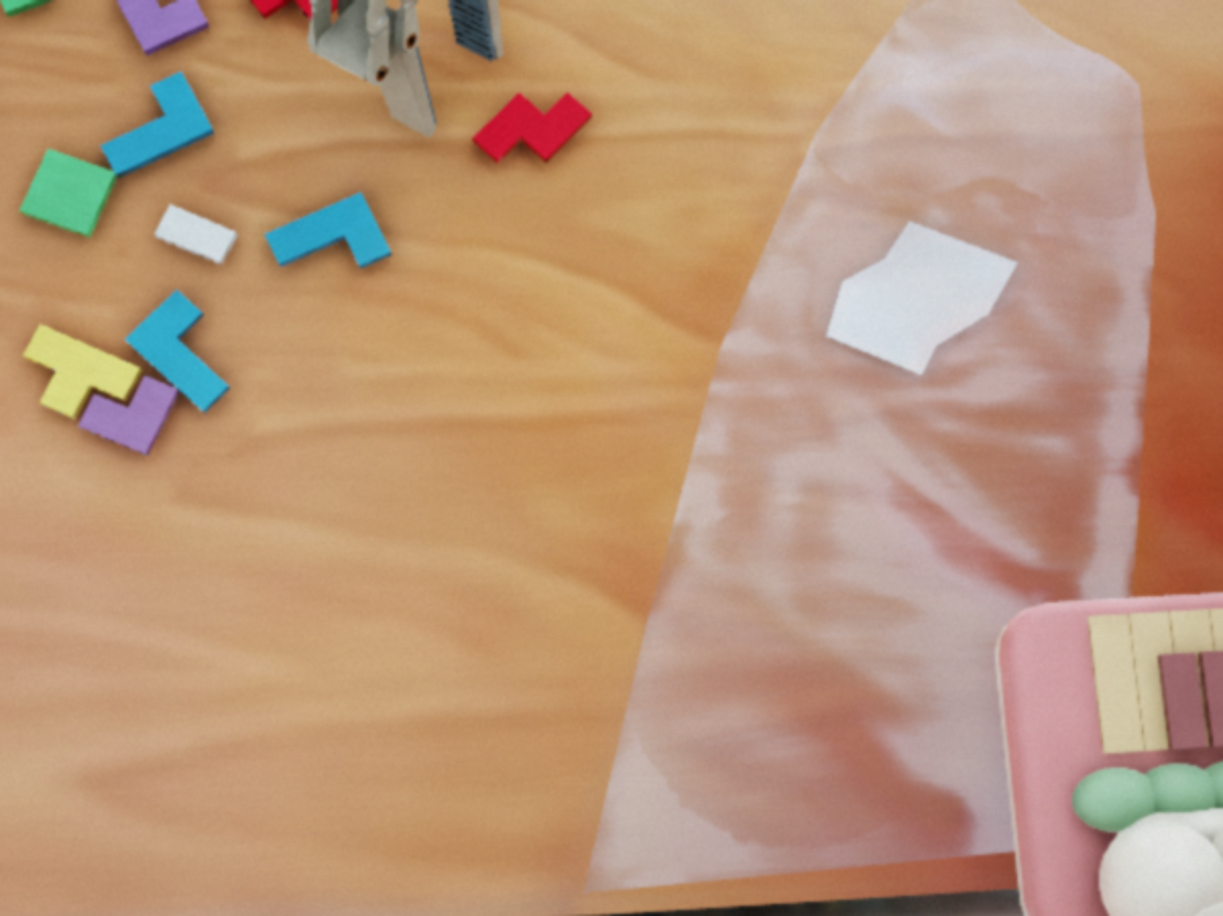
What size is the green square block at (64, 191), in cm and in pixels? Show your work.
Physical span ~ 3.1 cm
Opposite edges: (34, 178), (103, 208)
Span in the image = sqrt((103 - 34)**2 + (208 - 178)**2) = 75 px
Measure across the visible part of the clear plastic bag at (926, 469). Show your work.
Physical span ~ 38.6 cm
Opposite edges: (820, 870), (1044, 24)
Span in the image = sqrt((1044 - 820)**2 + (870 - 24)**2) = 875 px
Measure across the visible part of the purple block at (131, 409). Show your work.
Physical span ~ 3.1 cm
Opposite edges: (93, 393), (163, 423)
Span in the image = sqrt((163 - 93)**2 + (423 - 393)**2) = 76 px
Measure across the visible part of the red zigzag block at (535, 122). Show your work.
Physical span ~ 4.5 cm
Opposite edges: (496, 162), (567, 91)
Span in the image = sqrt((567 - 496)**2 + (162 - 91)**2) = 100 px
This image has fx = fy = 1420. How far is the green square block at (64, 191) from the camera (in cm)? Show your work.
Depth = focal length * physical span / span in the image = 1420 * 3.1 / 75 = 58.7 cm
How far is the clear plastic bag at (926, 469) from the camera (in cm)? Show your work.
Depth = focal length * physical span / span in the image = 1420 * 38.6 / 875 = 62.6 cm
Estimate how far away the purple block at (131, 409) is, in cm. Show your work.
Depth = focal length * physical span / span in the image = 1420 * 3.1 / 76 = 57.9 cm
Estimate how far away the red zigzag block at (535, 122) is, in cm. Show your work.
Depth = focal length * physical span / span in the image = 1420 * 4.5 / 100 = 63.9 cm
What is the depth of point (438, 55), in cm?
62.6
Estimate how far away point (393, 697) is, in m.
0.576
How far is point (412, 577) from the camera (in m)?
0.585
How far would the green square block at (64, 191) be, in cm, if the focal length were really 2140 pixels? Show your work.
Depth = focal length * physical span / span in the image = 2140 * 3.1 / 75 = 88.5 cm
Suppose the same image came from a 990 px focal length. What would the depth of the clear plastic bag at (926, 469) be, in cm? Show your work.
Depth = focal length * physical span / span in the image = 990 * 38.6 / 875 = 43.7 cm
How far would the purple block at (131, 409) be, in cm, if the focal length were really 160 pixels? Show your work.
Depth = focal length * physical span / span in the image = 160 * 3.1 / 76 = 6.5 cm
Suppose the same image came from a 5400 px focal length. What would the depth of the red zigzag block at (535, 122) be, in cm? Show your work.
Depth = focal length * physical span / span in the image = 5400 * 4.5 / 100 = 243.0 cm
